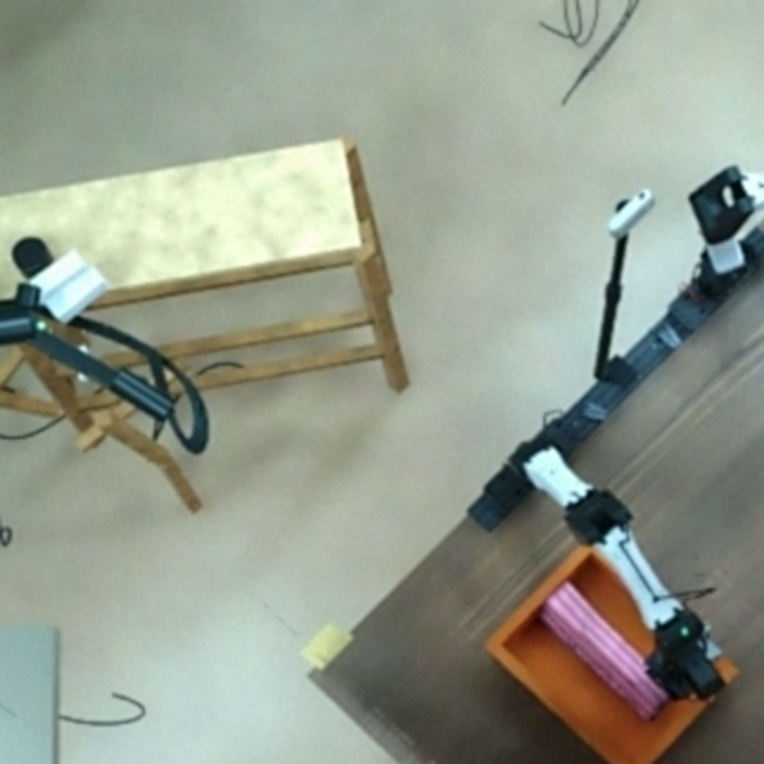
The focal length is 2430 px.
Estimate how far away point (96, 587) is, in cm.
528.8
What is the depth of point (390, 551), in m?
5.332
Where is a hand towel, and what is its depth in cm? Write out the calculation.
Position in the image: (646, 698)
Opposite edges: (549, 598), (661, 710)
Apparent span = sqrt((661 - 549)**2 + (710 - 598)**2) = 158 px
Actual span ~ 29.2 cm
Distance from the camera = focal length * actual span / apparent span = 2430 * 29.2 / 158 = 449.1 cm
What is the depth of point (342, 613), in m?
5.296
